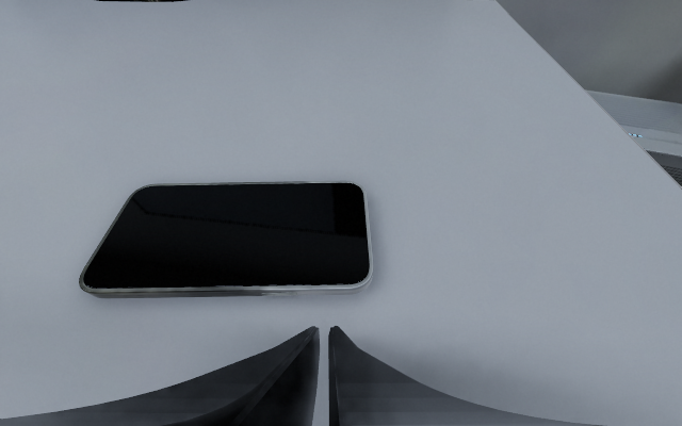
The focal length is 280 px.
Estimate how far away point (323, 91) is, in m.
0.272
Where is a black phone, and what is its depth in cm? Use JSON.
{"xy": [248, 224], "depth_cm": 15.8}
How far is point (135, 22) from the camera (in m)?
0.396
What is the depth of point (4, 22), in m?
0.399
